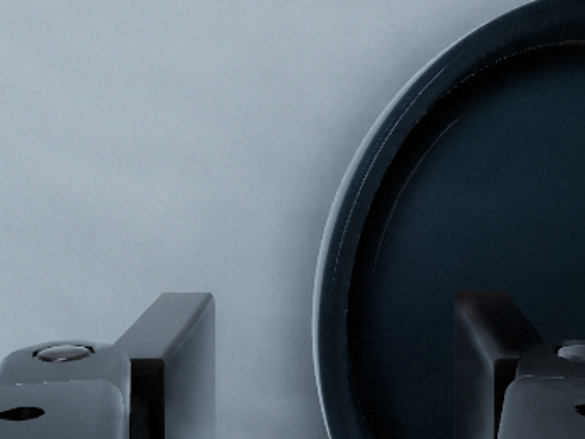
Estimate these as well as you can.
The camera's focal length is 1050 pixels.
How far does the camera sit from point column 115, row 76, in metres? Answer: 0.195m
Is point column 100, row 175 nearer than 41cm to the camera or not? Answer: yes
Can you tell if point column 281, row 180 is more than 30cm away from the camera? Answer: no
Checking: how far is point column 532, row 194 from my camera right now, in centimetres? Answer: 21.4cm
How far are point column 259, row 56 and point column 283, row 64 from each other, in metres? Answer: 0.005m
